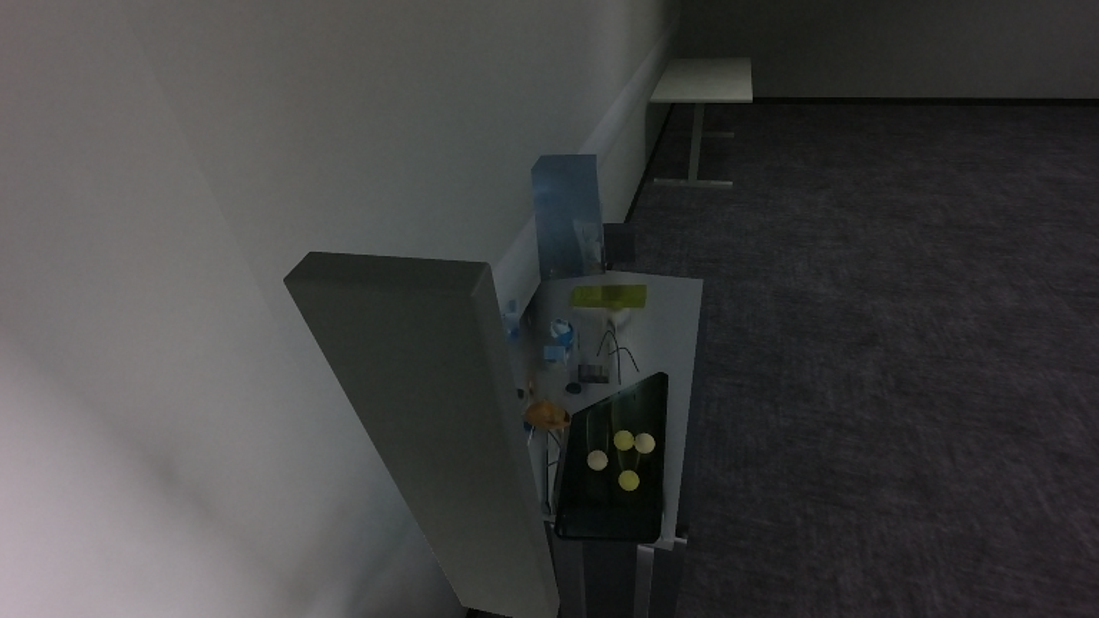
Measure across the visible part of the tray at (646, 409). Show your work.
True size ≈ 24.2 cm
Edges: (565, 454), (663, 459)
Size in the image = sqrt((663 - 565)^2 + (459 - 454)^2) = 98 px
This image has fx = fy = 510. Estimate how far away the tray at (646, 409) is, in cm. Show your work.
Distance = focal length * true size / size in the image = 510 * 24.2 / 98 = 125.9 cm
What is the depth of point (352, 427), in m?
0.947
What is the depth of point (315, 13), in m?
0.747
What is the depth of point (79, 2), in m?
0.476
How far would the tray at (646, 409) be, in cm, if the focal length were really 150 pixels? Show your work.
Distance = focal length * true size / size in the image = 150 * 24.2 / 98 = 37.0 cm
